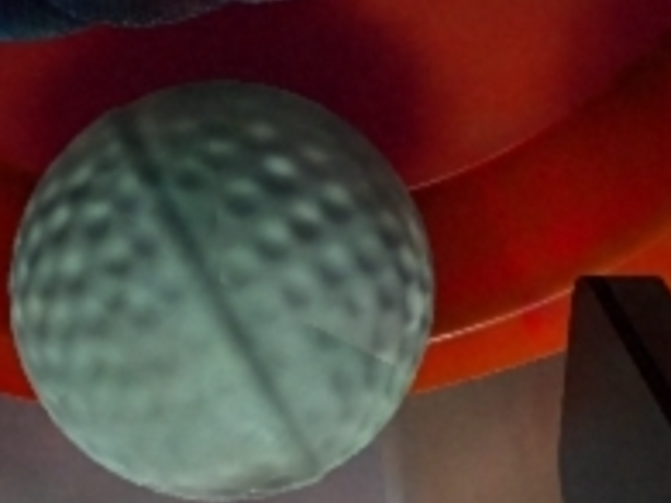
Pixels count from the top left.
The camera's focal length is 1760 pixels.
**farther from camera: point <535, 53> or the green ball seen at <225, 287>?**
point <535, 53>

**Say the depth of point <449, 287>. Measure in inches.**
7.3in

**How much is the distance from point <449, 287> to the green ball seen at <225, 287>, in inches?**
1.7in

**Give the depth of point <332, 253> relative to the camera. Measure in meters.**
0.151m

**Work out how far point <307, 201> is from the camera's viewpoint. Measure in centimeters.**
15.1cm

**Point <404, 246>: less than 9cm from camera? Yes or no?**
no

